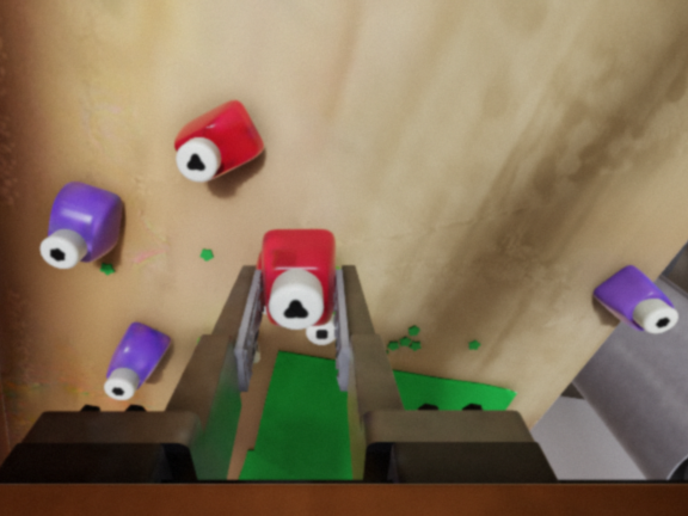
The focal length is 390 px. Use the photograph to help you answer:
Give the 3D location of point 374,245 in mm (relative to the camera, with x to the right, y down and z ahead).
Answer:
(15, -7, 204)

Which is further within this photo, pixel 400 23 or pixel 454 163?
pixel 454 163

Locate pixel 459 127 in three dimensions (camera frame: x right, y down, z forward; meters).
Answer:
(0.050, -0.058, 0.178)

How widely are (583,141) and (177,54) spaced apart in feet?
0.59

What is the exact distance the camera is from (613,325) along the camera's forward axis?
9.53 inches

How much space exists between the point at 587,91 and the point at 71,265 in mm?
232

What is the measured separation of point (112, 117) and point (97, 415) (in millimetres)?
144

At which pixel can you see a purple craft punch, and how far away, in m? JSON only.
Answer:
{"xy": [633, 302], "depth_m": 0.208}

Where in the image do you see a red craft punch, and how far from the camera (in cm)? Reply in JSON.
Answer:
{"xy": [296, 275], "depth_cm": 11.0}

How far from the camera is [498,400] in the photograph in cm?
26.3

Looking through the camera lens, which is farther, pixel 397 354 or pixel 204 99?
pixel 397 354

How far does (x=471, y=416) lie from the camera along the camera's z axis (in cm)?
6.8

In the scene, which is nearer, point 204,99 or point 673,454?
point 204,99

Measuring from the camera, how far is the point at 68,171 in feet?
0.57

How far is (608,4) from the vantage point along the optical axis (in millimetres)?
159

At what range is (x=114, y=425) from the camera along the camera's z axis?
6.3 centimetres

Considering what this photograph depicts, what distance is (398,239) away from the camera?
0.667 ft

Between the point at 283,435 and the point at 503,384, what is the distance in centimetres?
15.0

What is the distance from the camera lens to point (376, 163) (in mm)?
183
